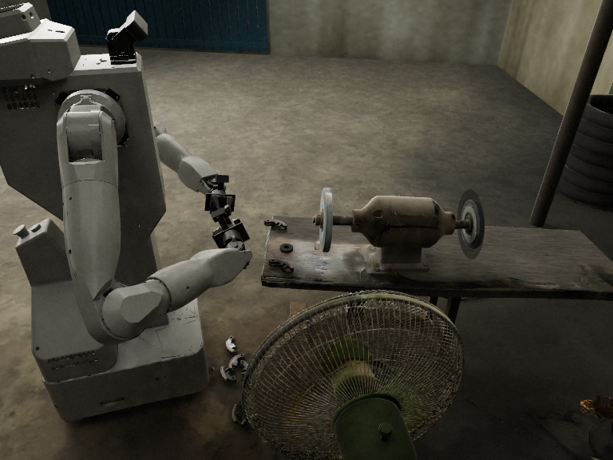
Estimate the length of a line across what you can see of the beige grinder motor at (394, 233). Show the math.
True size ~ 29.8 cm
Endpoints: (361, 233), (453, 233)
Size in the image = 453 - 361 = 92 px
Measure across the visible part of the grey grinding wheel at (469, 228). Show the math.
True size ~ 22.7 cm
Endpoints: (469, 189), (469, 258)
Size in the image = 258 - 189 = 69 px
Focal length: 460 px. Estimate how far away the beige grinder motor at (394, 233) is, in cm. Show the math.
Depth = focal length * true size / size in the image = 460 * 29.8 / 92 = 149.0 cm
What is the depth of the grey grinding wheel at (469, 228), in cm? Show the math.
Depth = focal length * true size / size in the image = 460 * 22.7 / 69 = 151.3 cm
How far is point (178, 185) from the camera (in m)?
3.00
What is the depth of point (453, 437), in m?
1.53
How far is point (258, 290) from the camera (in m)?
2.14
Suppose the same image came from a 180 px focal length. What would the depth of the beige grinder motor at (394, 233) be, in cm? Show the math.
Depth = focal length * true size / size in the image = 180 * 29.8 / 92 = 58.3 cm
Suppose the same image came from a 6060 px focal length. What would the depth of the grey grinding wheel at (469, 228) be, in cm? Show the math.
Depth = focal length * true size / size in the image = 6060 * 22.7 / 69 = 1993.7 cm
